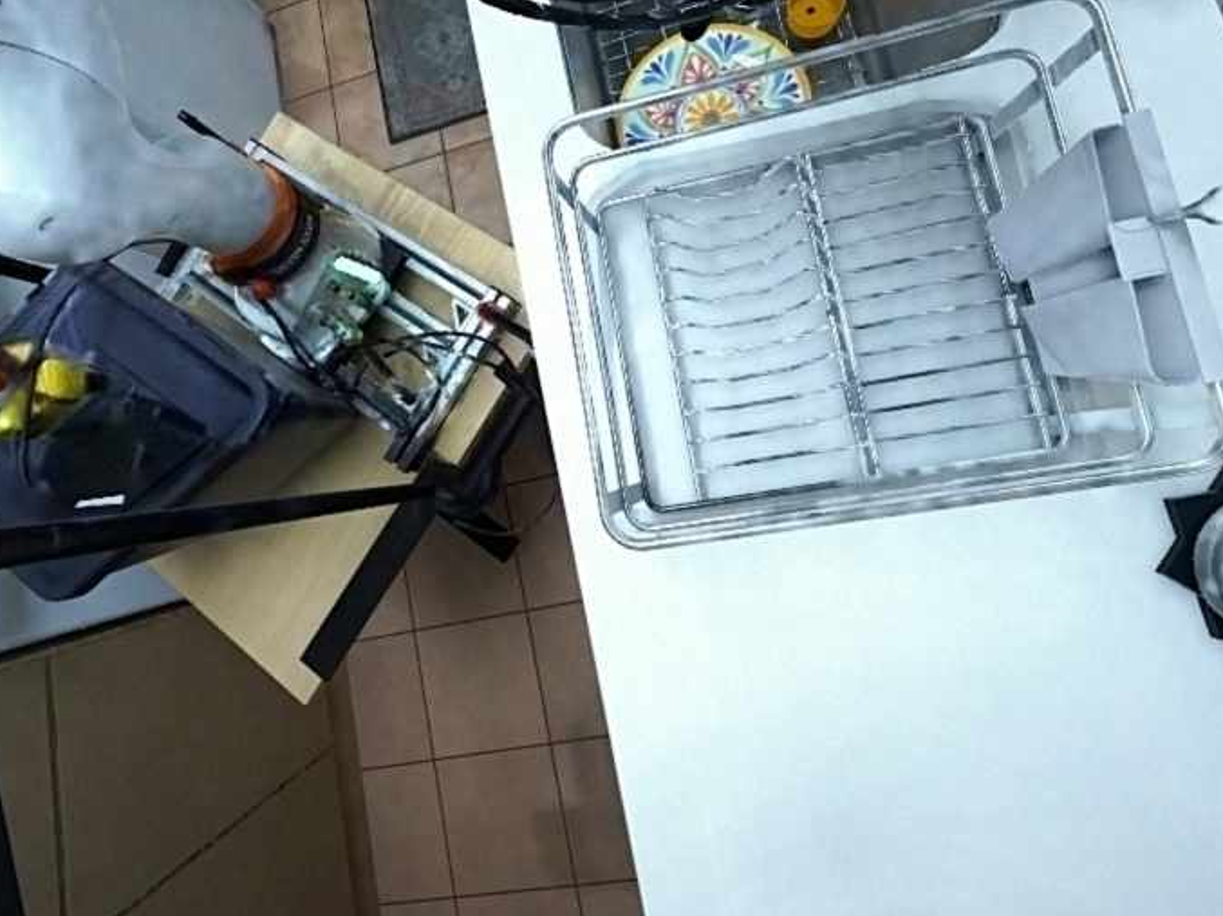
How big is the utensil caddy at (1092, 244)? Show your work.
Real size ≈ 15.4 cm
Endpoints: (1064, 153), (1136, 382)
Size in the image = √((1136 - 1064)² + (382 - 153)²) = 240 px
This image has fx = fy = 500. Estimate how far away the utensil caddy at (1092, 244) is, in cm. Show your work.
Distance = focal length · real size / size in the image = 500 · 15.4 / 240 = 32.1 cm
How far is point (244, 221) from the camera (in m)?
0.519
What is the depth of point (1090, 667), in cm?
39.5
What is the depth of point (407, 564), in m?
1.453
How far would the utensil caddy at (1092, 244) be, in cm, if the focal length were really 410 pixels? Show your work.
Distance = focal length · real size / size in the image = 410 · 15.4 / 240 = 26.3 cm
